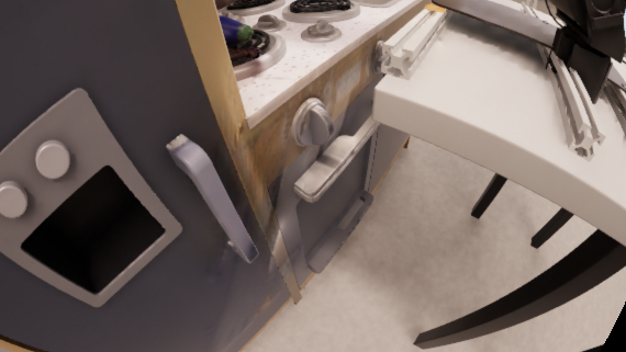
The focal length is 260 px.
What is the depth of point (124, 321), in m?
0.183
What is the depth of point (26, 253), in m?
0.099
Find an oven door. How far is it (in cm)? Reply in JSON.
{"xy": [314, 222], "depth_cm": 47.2}
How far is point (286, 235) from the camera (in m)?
0.367
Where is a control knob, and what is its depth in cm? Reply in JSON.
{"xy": [319, 126], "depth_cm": 26.9}
